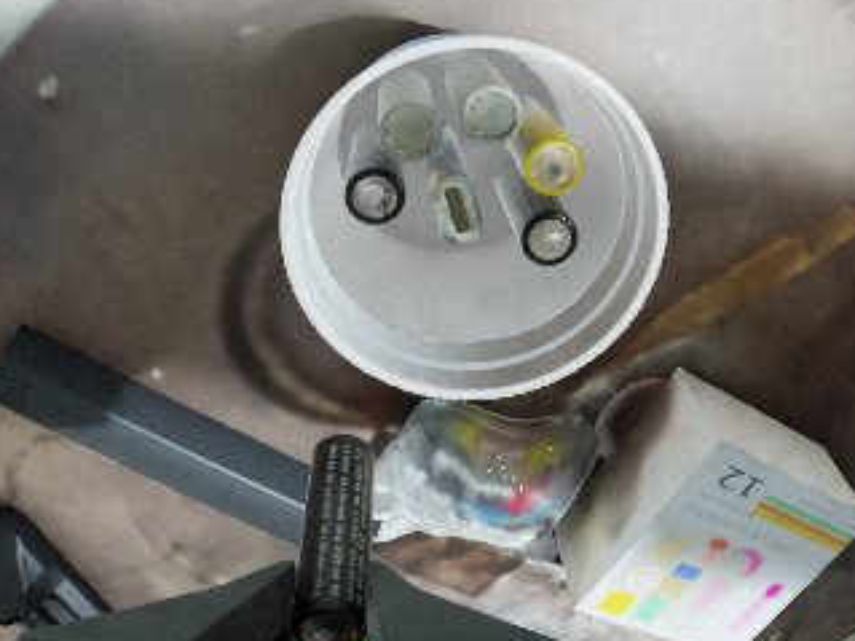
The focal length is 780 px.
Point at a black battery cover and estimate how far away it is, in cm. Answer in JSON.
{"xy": [242, 470], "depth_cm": 27.0}
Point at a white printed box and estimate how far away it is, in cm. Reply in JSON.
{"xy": [690, 556], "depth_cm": 24.8}
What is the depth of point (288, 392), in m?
0.264
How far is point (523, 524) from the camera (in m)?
0.277
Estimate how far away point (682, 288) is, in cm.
24.1
